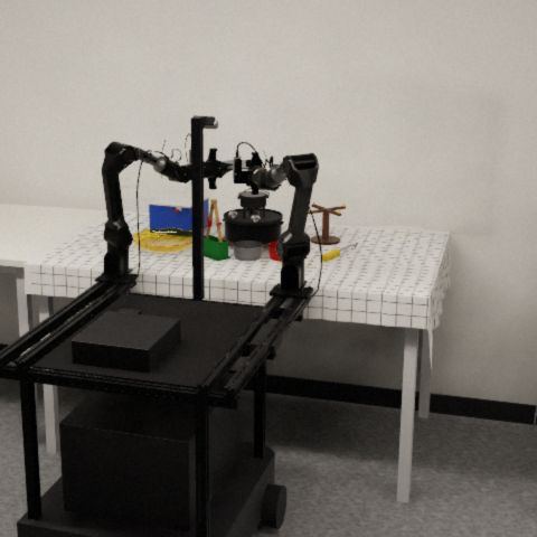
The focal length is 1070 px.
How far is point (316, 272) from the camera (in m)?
3.623
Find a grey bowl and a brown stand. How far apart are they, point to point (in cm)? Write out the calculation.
Grey bowl: pixel (250, 252), depth ≈ 374.9 cm
Brown stand: pixel (335, 239), depth ≈ 398.7 cm
Difference in the image plane ≈ 33.7 cm
Depth difference = 398.7 - 374.9 = 23.8 cm
Total distance = √(difference in the image plane² + depth difference²) = √(33.7² + 23.8²) = 41.3 cm
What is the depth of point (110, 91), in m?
4.380
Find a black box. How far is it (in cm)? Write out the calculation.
Location: (137, 346)
Opposite edges: (76, 336), (174, 347)
Span in the image = √((174 - 76)² + (347 - 336)²) = 99 px
Real span ≈ 28.4 cm
Distance from the camera = focal length · real span / span in the image = 1070 · 28.4 / 99 = 306.9 cm
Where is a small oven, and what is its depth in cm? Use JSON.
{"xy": [256, 203], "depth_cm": 390.5}
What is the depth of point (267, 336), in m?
3.075
